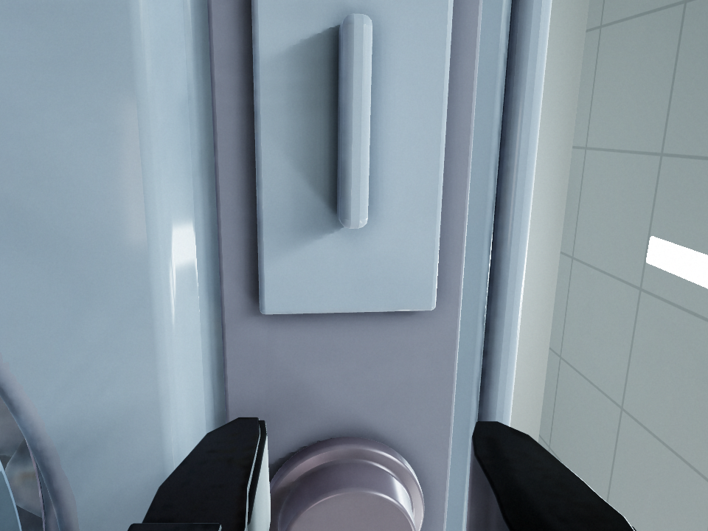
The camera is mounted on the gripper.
### the camera and the spot at (380,292) less than 0.4 metres apart?
yep

### Give me the depth of the spot at (355,92).
around 0.126 metres

### How much distance separates the camera from the spot at (259,522)?
around 0.095 metres

